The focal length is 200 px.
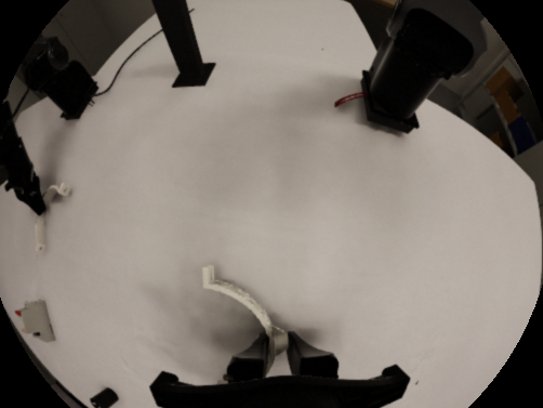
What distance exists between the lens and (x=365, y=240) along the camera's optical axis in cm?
20.0

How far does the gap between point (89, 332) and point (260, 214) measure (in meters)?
0.31

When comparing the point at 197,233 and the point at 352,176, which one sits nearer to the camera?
the point at 197,233

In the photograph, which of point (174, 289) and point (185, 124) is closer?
point (174, 289)

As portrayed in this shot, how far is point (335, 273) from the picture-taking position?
0.19m

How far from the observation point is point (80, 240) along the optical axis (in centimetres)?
18.6

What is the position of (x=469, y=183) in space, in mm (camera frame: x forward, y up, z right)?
(227, 37, 363)

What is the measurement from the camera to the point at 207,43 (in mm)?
285

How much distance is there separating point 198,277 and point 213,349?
8.3 cm

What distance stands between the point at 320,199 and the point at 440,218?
19.2 cm

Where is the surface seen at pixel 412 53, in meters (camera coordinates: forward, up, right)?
(0.120, 0.152, 0.144)

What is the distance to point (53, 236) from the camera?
0.598ft

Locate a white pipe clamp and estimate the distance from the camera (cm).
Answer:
(279, 340), 14.1 cm

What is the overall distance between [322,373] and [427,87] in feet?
0.91

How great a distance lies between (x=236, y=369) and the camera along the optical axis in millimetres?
83

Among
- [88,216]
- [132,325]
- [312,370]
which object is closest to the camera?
[312,370]

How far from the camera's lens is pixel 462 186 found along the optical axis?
0.734 feet

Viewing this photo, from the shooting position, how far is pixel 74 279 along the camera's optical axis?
0.17m
